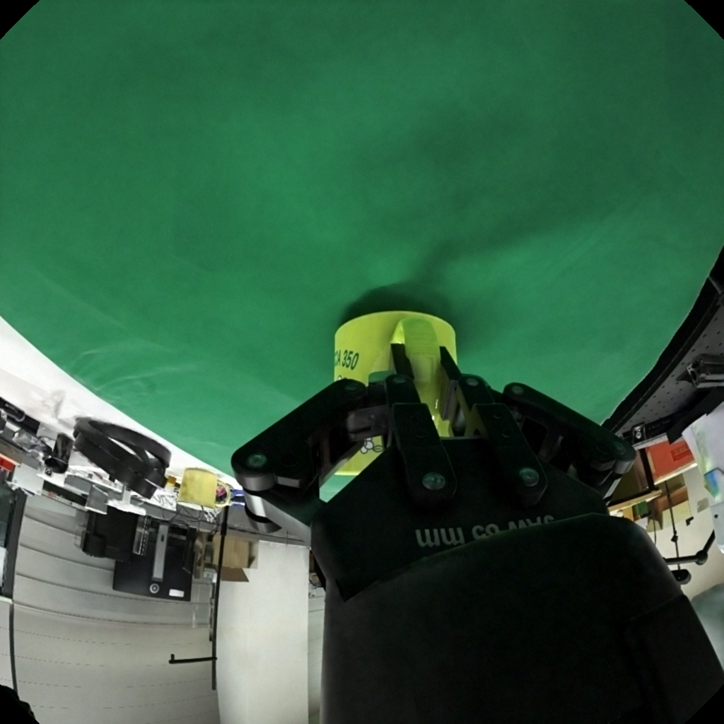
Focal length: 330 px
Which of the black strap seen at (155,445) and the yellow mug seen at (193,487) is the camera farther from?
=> the yellow mug
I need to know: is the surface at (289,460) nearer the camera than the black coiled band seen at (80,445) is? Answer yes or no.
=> yes
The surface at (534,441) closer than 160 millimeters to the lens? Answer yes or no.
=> yes
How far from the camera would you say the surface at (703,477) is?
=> 310 millimeters
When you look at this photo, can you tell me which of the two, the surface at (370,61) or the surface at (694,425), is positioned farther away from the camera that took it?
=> the surface at (694,425)
